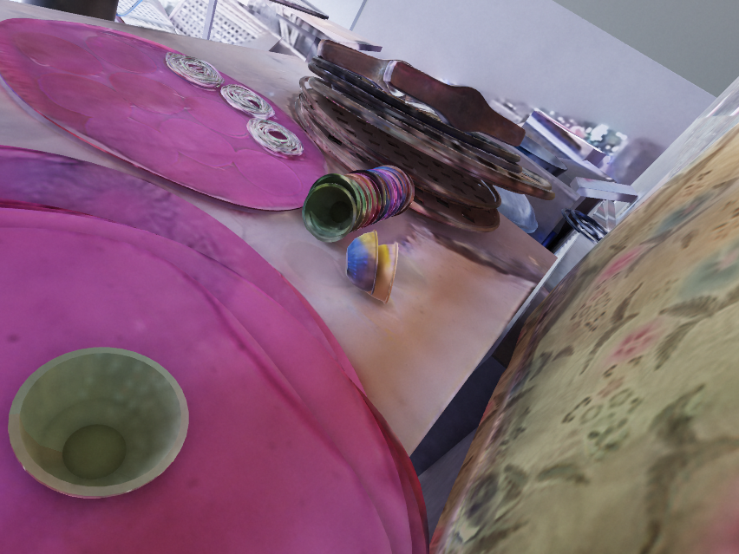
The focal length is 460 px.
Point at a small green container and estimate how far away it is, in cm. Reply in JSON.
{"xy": [83, 401], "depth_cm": 19.0}
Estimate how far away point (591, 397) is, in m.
0.344
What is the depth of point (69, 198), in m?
0.324
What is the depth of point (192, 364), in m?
0.238
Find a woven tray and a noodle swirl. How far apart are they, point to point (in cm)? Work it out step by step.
Woven tray: at (430, 141), depth ≈ 55.6 cm
Noodle swirl: at (239, 100), depth ≈ 60.5 cm
Difference across the image ≈ 25.1 cm
Depth difference = 60.5 − 55.6 = 4.9 cm
Total distance = √(difference across the image² + depth difference²) = √(25.1² + 4.9²) = 25.6 cm
